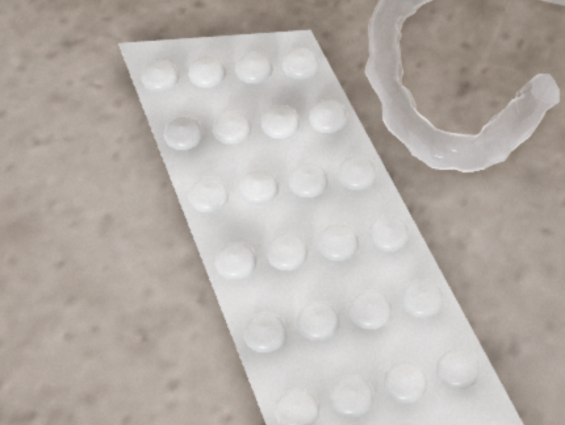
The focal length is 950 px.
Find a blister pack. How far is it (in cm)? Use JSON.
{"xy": [316, 350], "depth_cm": 21.1}
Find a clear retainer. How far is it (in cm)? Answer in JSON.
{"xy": [386, 49], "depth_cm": 24.4}
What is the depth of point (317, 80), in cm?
24.7
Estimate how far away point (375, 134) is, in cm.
24.3
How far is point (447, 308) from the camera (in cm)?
21.6
